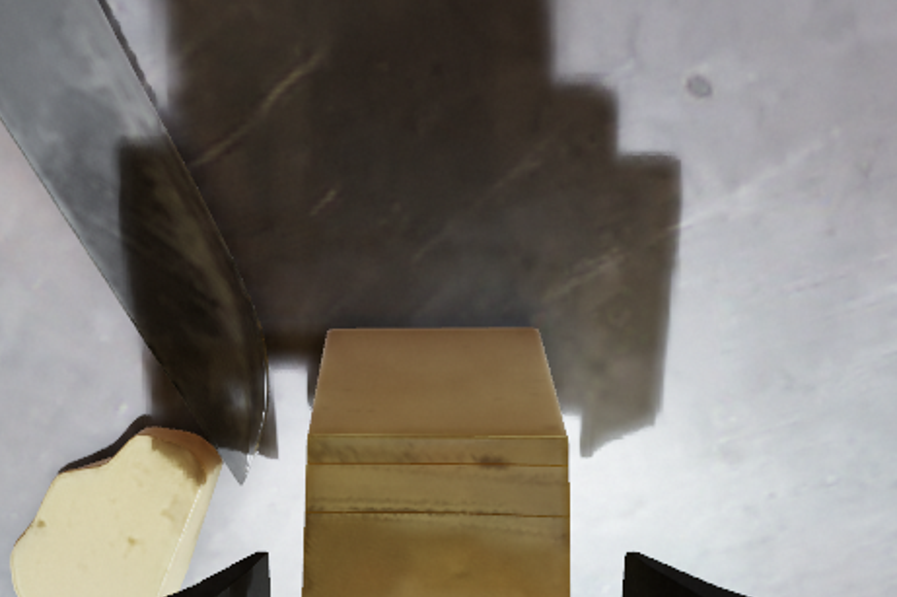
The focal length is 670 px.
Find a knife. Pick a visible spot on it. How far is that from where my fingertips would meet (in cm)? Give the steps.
Where the fingertips would meet: at (446, 576), depth ≈ 16.0 cm
Knife: at (109, 177), depth ≈ 16.9 cm
Ahead = object depth - fingertip depth = 16.9 - 16.0 = 0.9 cm
Right of the fingertips ≈ -8.5 cm
Down from the fingertips ≈ -9.7 cm
Distance = sqrt(ahead^2 + right^2 + down^2) = sqrt(0.9^2 + (-8.5)^2 + (-9.7)^2) = 12.9 cm
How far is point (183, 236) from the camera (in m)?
0.173
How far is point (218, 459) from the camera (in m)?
0.189
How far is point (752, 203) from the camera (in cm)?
17.5
